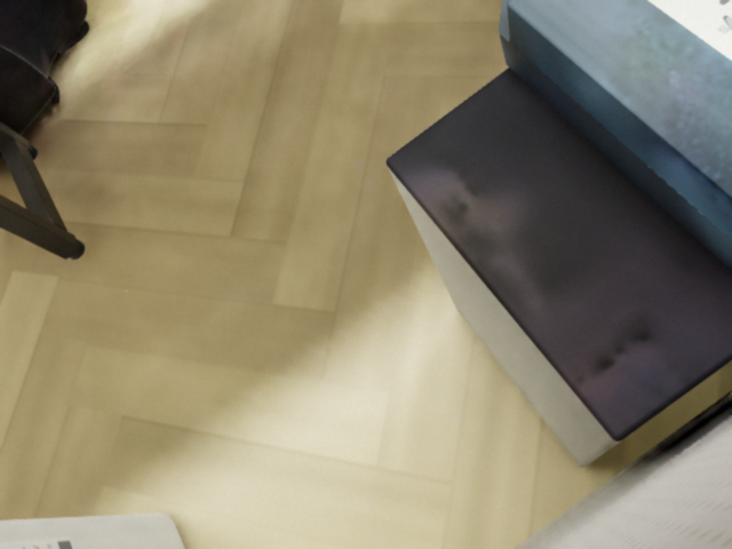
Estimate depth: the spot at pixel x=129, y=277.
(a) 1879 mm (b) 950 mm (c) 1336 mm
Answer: b
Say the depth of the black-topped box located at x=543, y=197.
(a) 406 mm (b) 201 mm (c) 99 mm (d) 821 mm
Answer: a
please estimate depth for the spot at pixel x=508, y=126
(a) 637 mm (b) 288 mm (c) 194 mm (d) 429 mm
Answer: d
